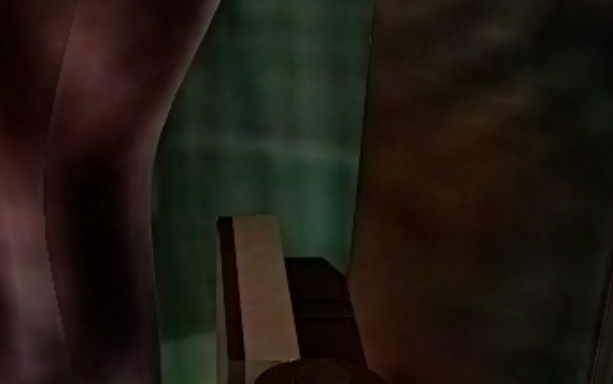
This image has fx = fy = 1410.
pixel (96, 330) distance from lens:
15 centimeters.
pixel (536, 329) z distance from camera:
27 centimeters.
range to pixel (186, 316):
34 centimeters.
larger camera distance pixel (567, 31) or pixel (246, 152):
Pixel (246, 152).
